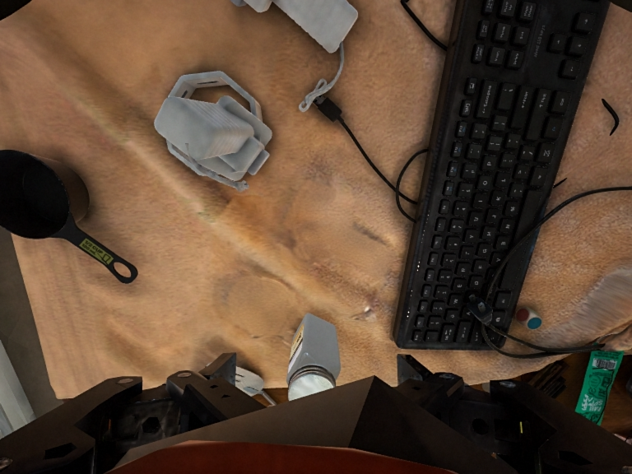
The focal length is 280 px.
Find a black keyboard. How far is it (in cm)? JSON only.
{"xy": [490, 62], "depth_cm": 26.0}
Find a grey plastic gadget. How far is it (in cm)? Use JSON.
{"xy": [199, 124], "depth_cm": 18.0}
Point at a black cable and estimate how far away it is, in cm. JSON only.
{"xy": [483, 315], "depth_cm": 30.1}
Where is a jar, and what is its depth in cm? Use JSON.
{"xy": [315, 341], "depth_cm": 29.2}
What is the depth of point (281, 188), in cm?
31.1
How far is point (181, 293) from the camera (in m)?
0.342
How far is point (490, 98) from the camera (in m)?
0.268
